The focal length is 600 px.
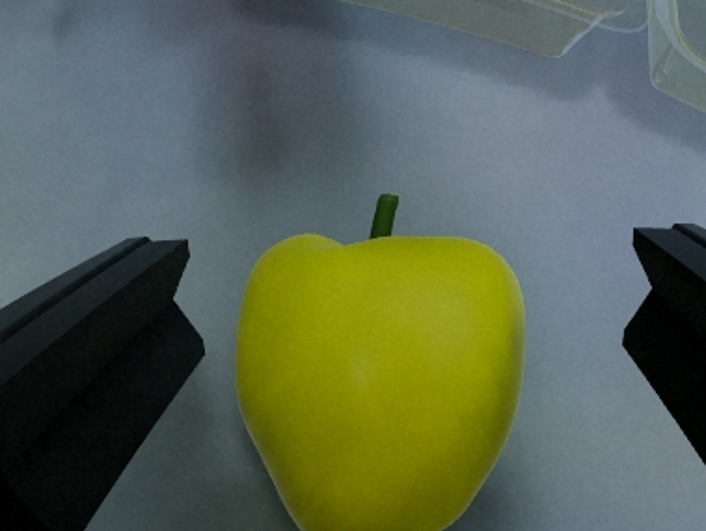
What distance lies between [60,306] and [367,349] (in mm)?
68

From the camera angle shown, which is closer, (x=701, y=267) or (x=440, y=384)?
(x=701, y=267)

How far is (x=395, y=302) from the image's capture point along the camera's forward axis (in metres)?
0.129

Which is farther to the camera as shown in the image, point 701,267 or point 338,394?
point 338,394

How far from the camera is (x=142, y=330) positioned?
0.298ft

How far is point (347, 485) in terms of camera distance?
0.425 ft

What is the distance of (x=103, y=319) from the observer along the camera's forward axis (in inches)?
2.79

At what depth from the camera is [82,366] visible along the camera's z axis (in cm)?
6.8

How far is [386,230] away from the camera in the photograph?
0.536 ft

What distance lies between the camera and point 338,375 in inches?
4.80

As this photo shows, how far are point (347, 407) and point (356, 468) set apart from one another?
17mm

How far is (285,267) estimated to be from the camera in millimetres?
137

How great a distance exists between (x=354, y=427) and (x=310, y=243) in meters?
0.047

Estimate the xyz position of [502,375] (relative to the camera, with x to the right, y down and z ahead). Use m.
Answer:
(0.034, 0.025, 0.131)

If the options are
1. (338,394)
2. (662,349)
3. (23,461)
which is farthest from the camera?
(338,394)

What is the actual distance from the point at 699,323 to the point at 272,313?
0.290 ft

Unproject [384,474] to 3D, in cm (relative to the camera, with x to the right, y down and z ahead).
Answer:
(0.7, 4.7, 13.1)
